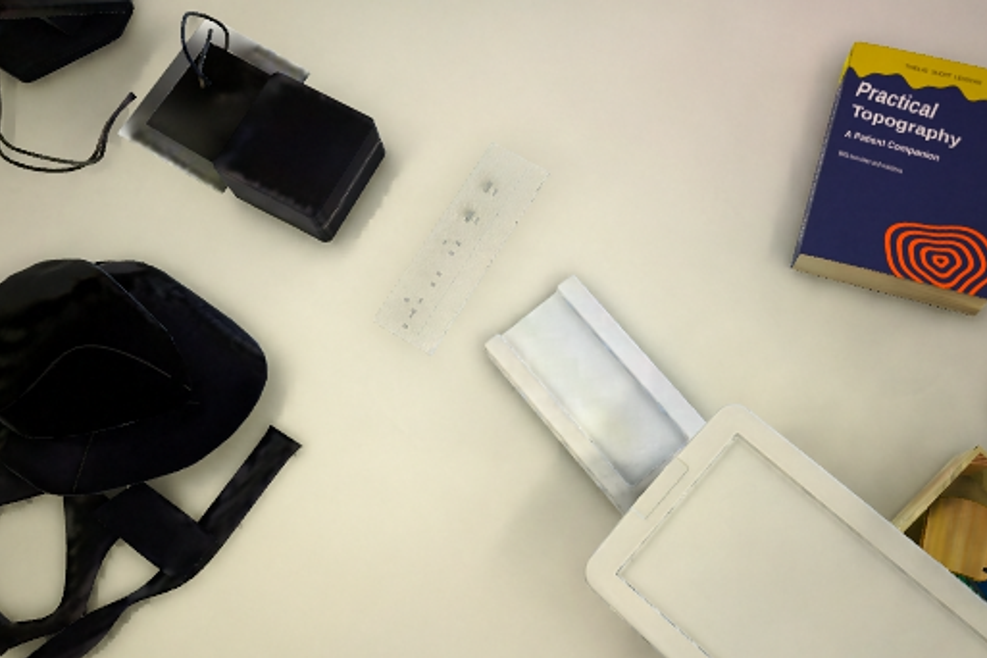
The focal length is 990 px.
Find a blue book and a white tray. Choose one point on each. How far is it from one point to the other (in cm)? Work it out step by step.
Blue book: pixel (893, 164), depth: about 96.8 cm
White tray: pixel (568, 366), depth: about 96.6 cm
Offset in the image plane: about 37.5 cm
Depth offset = 96.8 - 96.6 = 0.2 cm
Straight-line distance = sqrt(offset in the image plane^2 + depth offset^2) = sqrt(37.5^2 + 0.2^2) = 37.5 cm
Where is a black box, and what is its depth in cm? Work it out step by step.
Location: (299, 145)
Edges: (242, 118), (361, 193)
Span in the image = sqrt((361 - 242)^2 + (193 - 118)^2) = 141 px
Physical span: about 13.6 cm
Depth = focal length * physical span / span in the image = 990 * 13.6 / 141 = 95.5 cm
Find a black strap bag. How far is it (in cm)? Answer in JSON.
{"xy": [81, 358], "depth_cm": 92.2}
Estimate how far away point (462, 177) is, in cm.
103.6
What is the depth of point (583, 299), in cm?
96.9
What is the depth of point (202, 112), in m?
1.068
